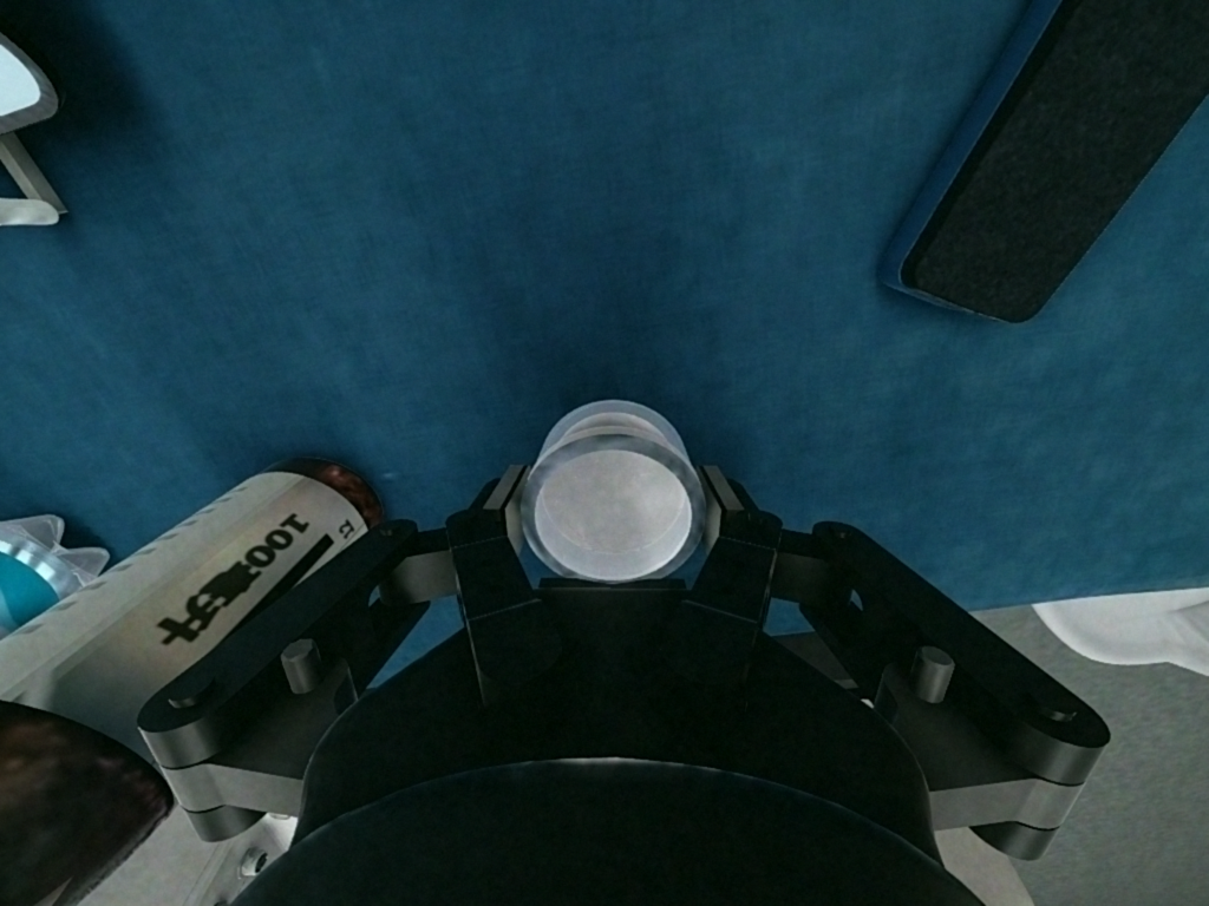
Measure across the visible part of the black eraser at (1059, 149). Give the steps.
Physical span ~ 5.8 cm
Opposite edges: (975, 100), (1133, 192)
Apparent span = sqrt((1133 - 975)**2 + (192 - 100)**2) = 183 px
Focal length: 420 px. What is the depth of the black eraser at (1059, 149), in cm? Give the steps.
Distance from the camera = focal length * physical span / apparent span = 420 * 5.8 / 183 = 13.3 cm
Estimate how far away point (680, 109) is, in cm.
14.7
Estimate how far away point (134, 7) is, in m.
0.138
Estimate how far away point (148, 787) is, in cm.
11.0
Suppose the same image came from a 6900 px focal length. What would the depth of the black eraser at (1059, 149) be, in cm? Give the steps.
Distance from the camera = focal length * physical span / apparent span = 6900 * 5.8 / 183 = 218.7 cm
